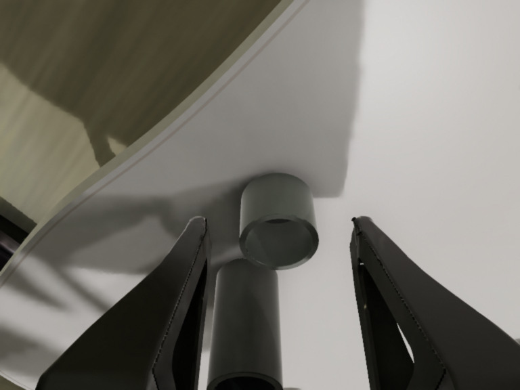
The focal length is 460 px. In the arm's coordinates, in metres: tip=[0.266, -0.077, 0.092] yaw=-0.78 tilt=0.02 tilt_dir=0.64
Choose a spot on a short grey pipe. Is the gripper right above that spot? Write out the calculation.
Short grey pipe: at (297, 238)
Spot straight below the gripper: (278, 190)
Error right in the picture ≈ 0.006 m
Error up in the picture ≈ -0.012 m
Picture right, in the arm's axes = (cos(yaw), sin(yaw)) = (cos(-0.78), sin(-0.78)) = (0.711, -0.703)
Picture up, in the arm's axes = (-sin(yaw), cos(yaw)) = (0.703, 0.711)
Move = error right × picture right + error up × picture up = 0.006 × (0.711, -0.703) + (-0.012) × (0.703, 0.711) = (-0.004, -0.013) m
Goal = tip + move = (0.266, -0.077) + (-0.004, -0.013) = (0.262, -0.090) m
Length of the move = √((-0.004)² + (-0.013)²) = 0.014 m
Lined up (within 0.02 m)? 0.014 < 0.02, so yes
